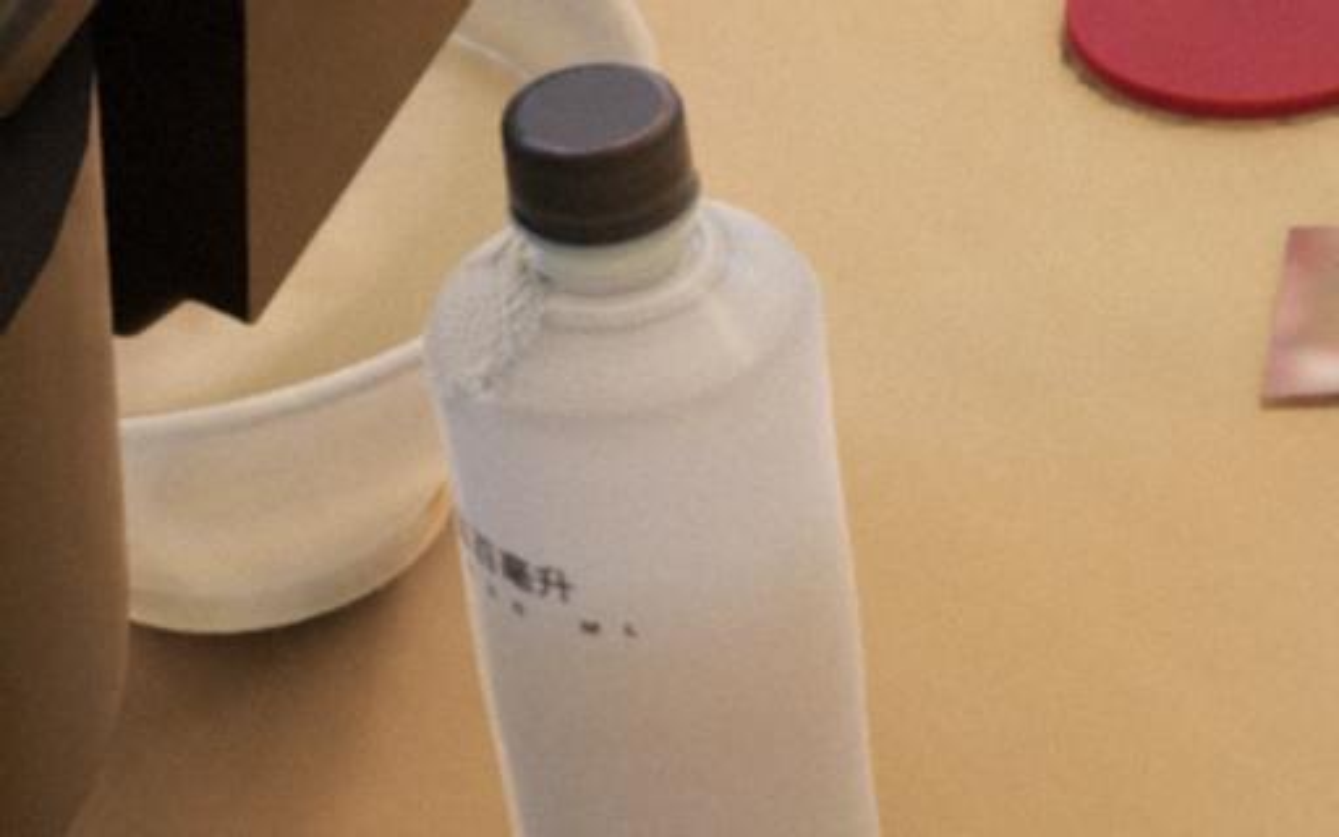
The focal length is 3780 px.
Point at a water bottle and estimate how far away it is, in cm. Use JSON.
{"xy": [623, 516], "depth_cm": 58.8}
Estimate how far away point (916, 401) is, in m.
0.821
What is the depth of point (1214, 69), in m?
0.900
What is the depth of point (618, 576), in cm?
59.6
